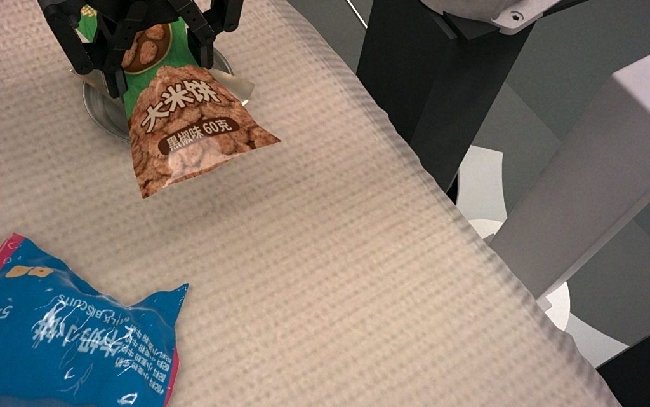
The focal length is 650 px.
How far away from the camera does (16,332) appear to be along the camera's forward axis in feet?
1.490

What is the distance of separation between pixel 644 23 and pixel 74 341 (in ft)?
6.055

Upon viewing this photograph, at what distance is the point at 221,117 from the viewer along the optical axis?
0.467m

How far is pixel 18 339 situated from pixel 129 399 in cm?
8.7

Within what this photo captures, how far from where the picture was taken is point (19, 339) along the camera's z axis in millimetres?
453

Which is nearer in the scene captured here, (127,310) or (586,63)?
(127,310)

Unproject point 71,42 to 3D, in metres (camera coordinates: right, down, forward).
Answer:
(-0.163, -0.103, 0.419)

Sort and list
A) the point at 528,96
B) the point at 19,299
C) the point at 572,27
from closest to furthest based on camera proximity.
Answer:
the point at 19,299 < the point at 528,96 < the point at 572,27

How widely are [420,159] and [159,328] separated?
1.817 ft

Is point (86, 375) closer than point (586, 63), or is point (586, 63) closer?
point (86, 375)

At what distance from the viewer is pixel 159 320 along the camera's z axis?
1.606ft

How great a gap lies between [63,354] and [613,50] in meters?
1.699

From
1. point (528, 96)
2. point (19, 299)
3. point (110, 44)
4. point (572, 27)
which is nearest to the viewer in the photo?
point (110, 44)

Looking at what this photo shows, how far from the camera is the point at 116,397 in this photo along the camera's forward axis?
1.488 ft

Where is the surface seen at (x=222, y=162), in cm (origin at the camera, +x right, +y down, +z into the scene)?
(-7.2, -2.9, 45.7)

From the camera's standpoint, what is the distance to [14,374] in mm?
451

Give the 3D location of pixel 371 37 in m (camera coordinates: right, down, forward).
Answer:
(0.061, -0.220, 0.866)

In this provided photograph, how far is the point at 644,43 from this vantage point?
5.868 ft

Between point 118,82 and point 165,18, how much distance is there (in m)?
0.062

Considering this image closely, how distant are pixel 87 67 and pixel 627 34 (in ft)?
5.661

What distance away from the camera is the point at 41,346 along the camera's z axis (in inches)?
17.81

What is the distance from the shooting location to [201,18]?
450 millimetres
